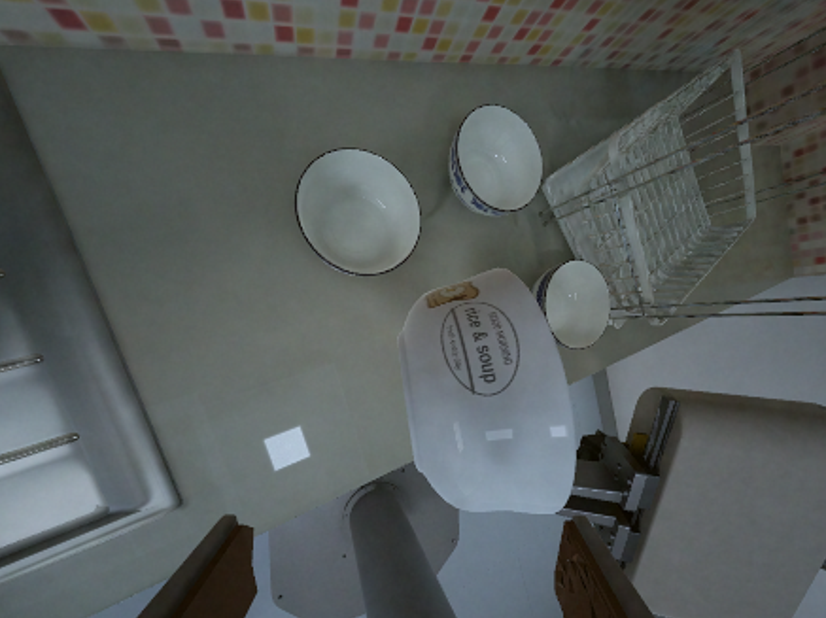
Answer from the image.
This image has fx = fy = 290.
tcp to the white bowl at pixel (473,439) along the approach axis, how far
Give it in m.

0.039 m ahead.

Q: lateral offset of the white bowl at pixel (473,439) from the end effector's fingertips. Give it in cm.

About 2.5 cm right.

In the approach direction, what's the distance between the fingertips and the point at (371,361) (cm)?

34.5 cm along the approach axis.

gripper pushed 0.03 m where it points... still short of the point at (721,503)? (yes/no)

Yes.

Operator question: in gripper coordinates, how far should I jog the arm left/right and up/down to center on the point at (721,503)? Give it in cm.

Go 16.4 cm right and 4.8 cm down.

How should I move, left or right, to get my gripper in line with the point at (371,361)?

It's left for the point at (371,361).

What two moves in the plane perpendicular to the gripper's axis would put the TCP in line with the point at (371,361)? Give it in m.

Go 0.075 m left and 0.072 m down.

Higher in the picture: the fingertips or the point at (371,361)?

The point at (371,361) is higher in the picture.

